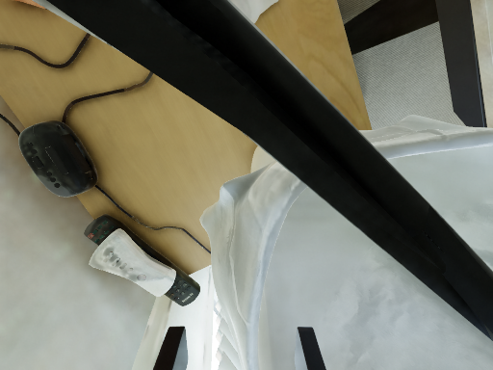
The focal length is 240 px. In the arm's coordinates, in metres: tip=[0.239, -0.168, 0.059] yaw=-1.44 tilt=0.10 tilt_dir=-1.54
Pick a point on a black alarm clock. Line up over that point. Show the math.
Black alarm clock: pixel (66, 176)
Where the gripper would land: (239, 320)
Error right in the picture ≈ -0.218 m
Error up in the picture ≈ 0.012 m
Picture right, in the arm's axes = (cos(yaw), sin(yaw)) = (cos(-1.44), sin(-1.44)) = (0.130, -0.991)
Picture up, in the arm's axes = (-sin(yaw), cos(yaw)) = (0.991, 0.130)
Move = error right · picture right + error up · picture up = -0.218 · (0.130, -0.991) + 0.012 · (0.991, 0.130) = (-0.016, 0.218) m
Goal = tip + move = (0.239, -0.168) + (-0.016, 0.218) = (0.223, 0.050) m
Length of the move = √((-0.016)² + 0.218²) = 0.219 m
Lined up before the move (within 0.02 m)? 0.219 ≥ 0.02, so no
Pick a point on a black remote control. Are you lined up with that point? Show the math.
Black remote control: pixel (97, 232)
Where the gripper would land: (239, 320)
Error right in the picture ≈ -0.203 m
Error up in the picture ≈ -0.083 m (as if seen from straight overhead; perspective puts the point's pixel above the landing spot)
Picture right, in the arm's axes = (cos(yaw), sin(yaw)) = (cos(-1.44), sin(-1.44)) = (0.130, -0.991)
Picture up, in the arm's axes = (-sin(yaw), cos(yaw)) = (0.991, 0.130)
Move = error right · picture right + error up · picture up = -0.203 · (0.130, -0.991) + (-0.083) · (0.991, 0.130) = (-0.109, 0.190) m
Goal = tip + move = (0.239, -0.168) + (-0.109, 0.190) = (0.130, 0.022) m
Length of the move = √((-0.109)² + 0.190²) = 0.219 m
Lined up (within 0.02 m)? 0.219 ≥ 0.02, so no
